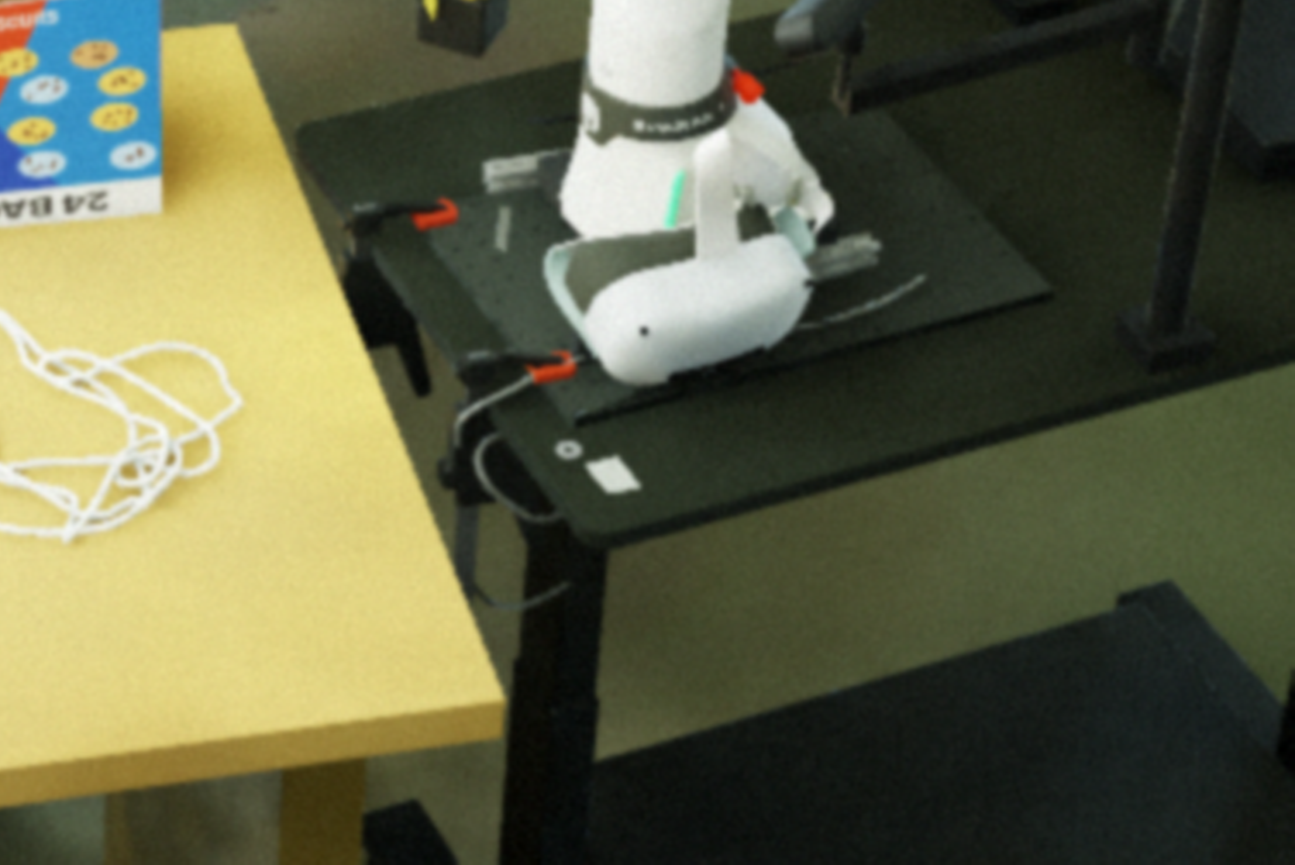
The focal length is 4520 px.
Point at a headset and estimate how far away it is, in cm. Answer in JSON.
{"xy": [659, 322], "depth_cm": 361.5}
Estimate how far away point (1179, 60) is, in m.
4.033
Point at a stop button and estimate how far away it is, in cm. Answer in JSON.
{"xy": [459, 29], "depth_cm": 395.1}
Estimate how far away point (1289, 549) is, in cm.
509.8
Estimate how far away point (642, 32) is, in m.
3.670
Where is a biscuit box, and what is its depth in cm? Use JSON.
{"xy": [32, 108], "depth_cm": 384.8}
